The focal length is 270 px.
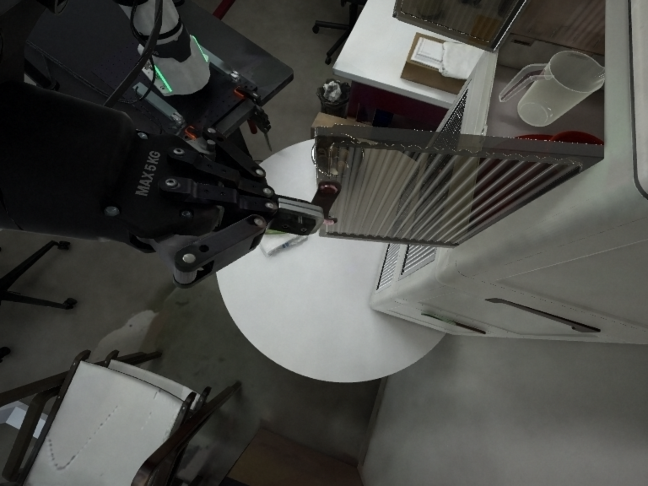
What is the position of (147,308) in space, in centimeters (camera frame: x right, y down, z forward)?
(-105.5, 39.0, 159.9)

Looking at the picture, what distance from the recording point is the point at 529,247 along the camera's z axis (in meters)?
0.23

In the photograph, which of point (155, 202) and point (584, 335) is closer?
point (155, 202)

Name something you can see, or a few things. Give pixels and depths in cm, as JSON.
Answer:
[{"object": "office chair", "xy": [56, 305], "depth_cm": 149.0}, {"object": "clear measuring jug", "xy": [557, 93], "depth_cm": 40.7}, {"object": "long cardboard box", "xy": [422, 72], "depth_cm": 113.7}, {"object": "clamp", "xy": [259, 119], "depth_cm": 91.6}]

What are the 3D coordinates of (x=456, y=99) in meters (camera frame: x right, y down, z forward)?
(0.298, -0.323, 0.605)

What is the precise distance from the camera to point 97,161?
4.86 inches

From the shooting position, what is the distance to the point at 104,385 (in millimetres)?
970

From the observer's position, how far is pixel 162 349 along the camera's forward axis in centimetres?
153.4

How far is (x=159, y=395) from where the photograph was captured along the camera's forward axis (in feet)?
3.16

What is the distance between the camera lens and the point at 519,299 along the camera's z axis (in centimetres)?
35.1

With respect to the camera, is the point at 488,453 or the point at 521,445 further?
the point at 488,453

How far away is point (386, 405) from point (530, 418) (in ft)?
3.01

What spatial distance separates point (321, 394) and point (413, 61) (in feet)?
5.53

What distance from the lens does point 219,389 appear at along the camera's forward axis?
4.862 ft

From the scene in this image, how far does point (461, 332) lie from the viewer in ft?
2.55

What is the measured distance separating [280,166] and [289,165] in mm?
37

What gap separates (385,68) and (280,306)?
1130mm

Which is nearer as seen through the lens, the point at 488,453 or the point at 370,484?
the point at 488,453
